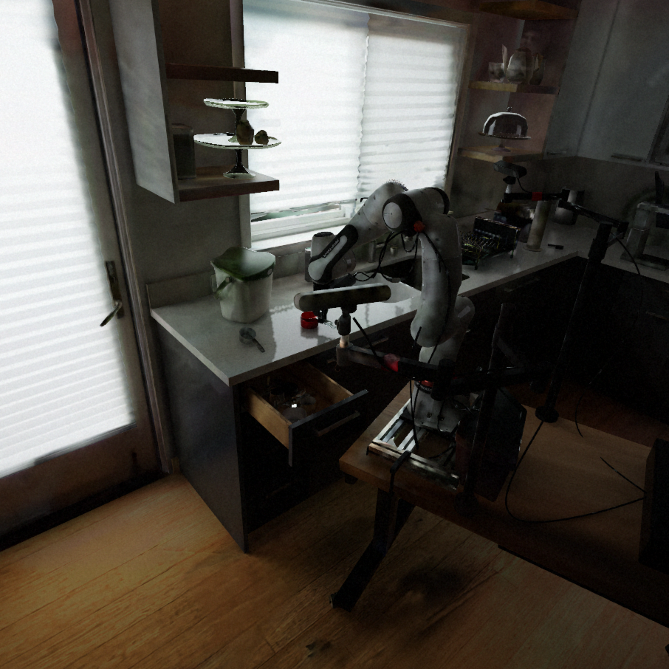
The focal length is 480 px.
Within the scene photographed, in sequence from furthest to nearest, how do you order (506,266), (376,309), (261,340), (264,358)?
(506,266) → (376,309) → (261,340) → (264,358)

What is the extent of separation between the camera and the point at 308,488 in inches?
84.56

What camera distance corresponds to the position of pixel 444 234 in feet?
4.22

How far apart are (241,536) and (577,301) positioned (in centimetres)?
156.1

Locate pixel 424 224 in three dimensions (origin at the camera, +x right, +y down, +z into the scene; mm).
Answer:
(244, -294, 1307)

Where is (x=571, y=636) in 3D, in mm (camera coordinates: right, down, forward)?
(893, 1138, 1773)

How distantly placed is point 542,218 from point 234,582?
98.99 inches

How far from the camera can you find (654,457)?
1.36 meters

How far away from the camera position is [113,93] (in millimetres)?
1630

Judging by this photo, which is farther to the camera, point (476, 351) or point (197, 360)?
point (476, 351)

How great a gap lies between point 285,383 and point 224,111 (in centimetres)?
106.8

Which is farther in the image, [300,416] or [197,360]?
[197,360]

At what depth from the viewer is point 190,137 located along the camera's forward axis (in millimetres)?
1651

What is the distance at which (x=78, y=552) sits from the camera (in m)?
2.01

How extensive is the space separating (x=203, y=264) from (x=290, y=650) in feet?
5.02

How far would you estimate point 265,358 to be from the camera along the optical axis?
5.563 ft

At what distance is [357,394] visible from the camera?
5.239 ft
